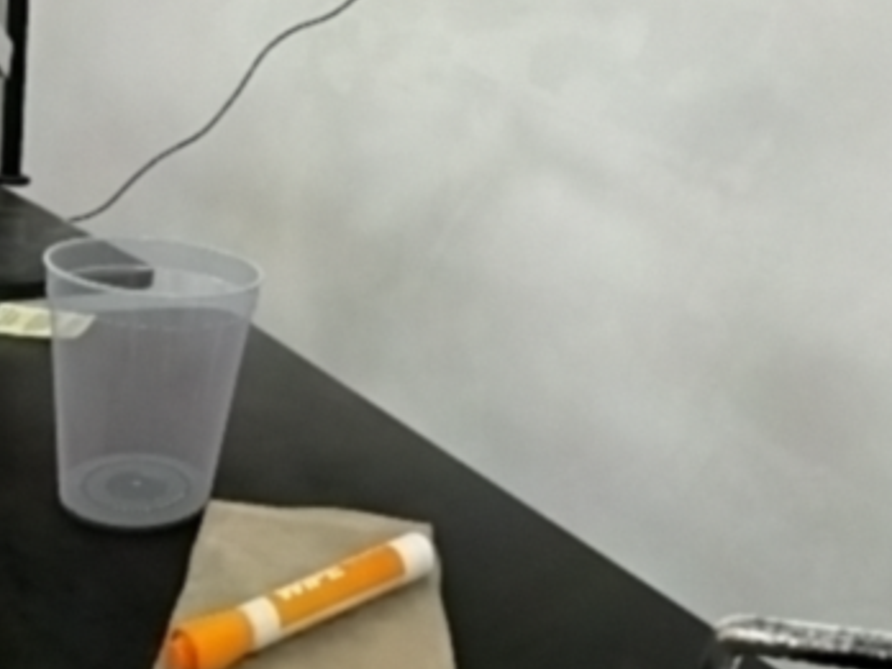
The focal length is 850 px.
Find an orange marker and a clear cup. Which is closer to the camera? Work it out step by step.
Orange marker: pixel (283, 619), depth ≈ 30.7 cm
Clear cup: pixel (183, 329), depth ≈ 33.9 cm
Depths: 30.7 < 33.9
Closer to the camera: orange marker
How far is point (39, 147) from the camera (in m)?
2.22
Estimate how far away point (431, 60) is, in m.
1.33
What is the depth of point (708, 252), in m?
1.07
